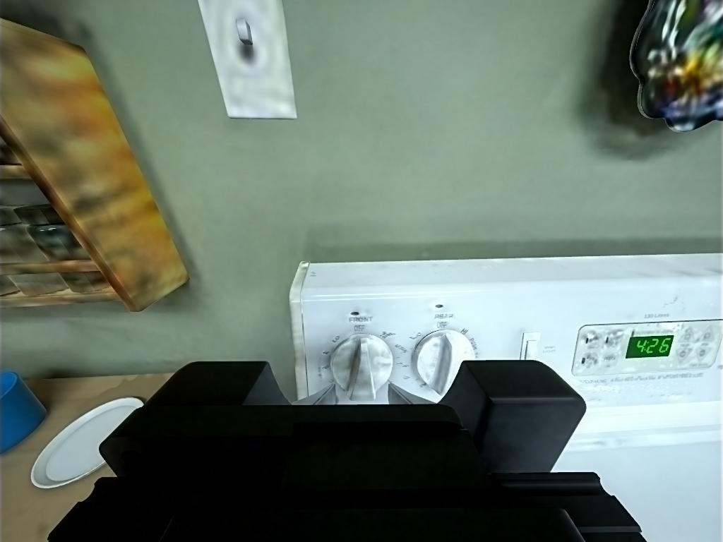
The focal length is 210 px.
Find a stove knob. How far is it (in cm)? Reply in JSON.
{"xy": [357, 359], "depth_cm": 16.6}
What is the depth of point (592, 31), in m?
0.20
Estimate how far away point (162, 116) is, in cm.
21.2
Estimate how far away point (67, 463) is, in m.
0.27
